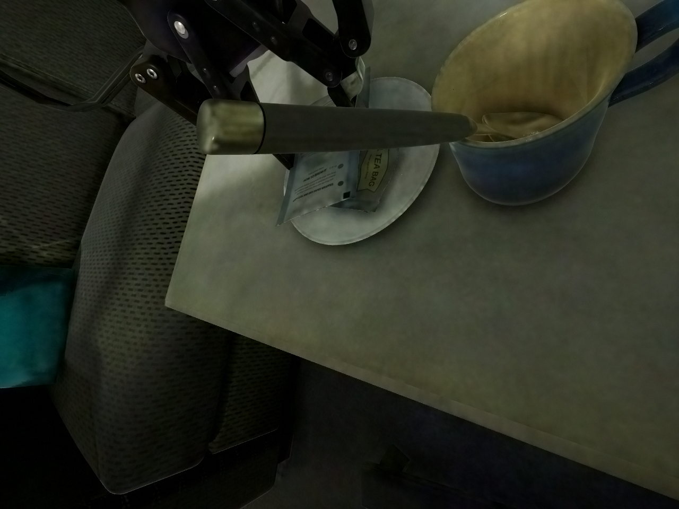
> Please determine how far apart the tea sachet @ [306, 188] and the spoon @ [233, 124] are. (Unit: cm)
Approximately 12.1 cm
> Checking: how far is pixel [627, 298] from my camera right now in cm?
Approximately 11.6 cm
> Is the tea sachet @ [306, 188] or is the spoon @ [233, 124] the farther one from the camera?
The tea sachet
